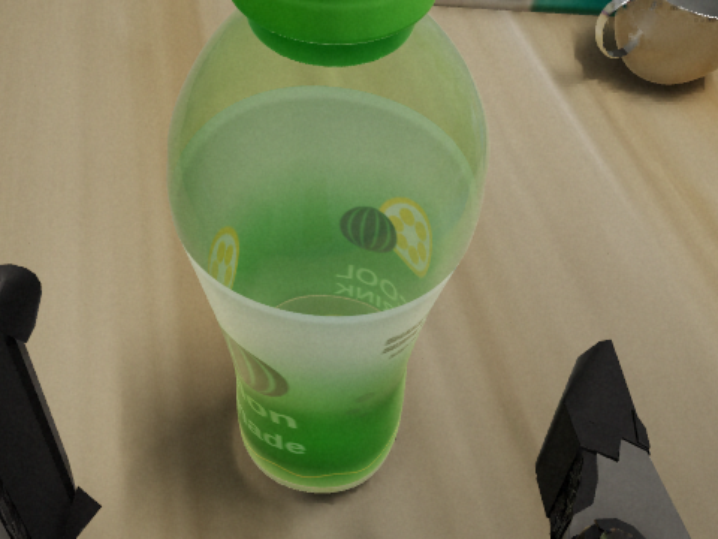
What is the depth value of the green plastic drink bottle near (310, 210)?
3.6 inches
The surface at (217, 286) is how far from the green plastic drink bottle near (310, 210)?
1.2 inches
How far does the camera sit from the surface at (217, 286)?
4.4 inches
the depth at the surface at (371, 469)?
8.6 inches
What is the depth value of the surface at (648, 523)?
3.6 inches
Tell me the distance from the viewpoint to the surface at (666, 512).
3.6 inches
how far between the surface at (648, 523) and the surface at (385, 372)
2.7 inches
